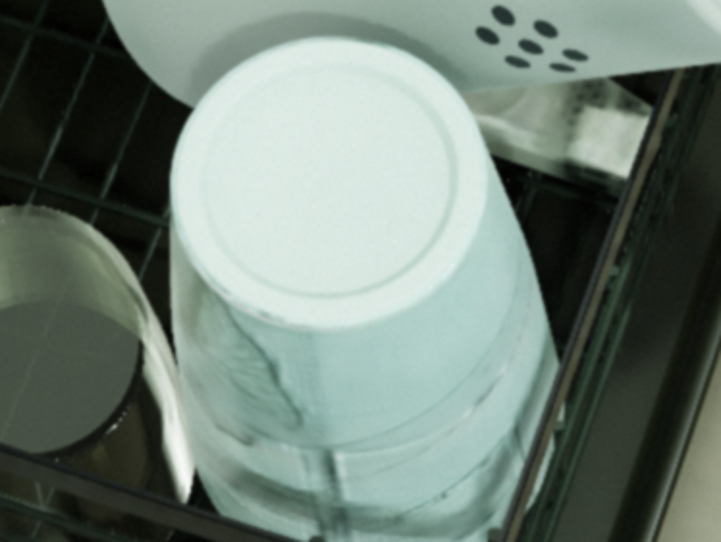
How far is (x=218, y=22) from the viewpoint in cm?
86.3

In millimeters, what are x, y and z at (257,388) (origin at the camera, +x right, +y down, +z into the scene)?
(-22, 25, 808)

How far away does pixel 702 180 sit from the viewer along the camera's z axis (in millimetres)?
944

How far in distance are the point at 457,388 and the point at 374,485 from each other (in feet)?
0.118

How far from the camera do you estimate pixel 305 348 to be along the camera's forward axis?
0.784 m

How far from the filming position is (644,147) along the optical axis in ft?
2.704

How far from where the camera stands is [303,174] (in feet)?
2.594

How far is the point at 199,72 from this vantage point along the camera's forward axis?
0.883 m

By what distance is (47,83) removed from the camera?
96.7 centimetres

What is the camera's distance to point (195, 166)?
791 millimetres

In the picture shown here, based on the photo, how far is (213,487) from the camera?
0.889m

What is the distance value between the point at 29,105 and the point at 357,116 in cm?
19.0

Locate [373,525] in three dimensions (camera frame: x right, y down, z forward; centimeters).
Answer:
(0.3, 5.7, 85.8)

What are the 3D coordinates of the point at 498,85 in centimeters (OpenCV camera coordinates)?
(3.0, -4.1, 83.4)
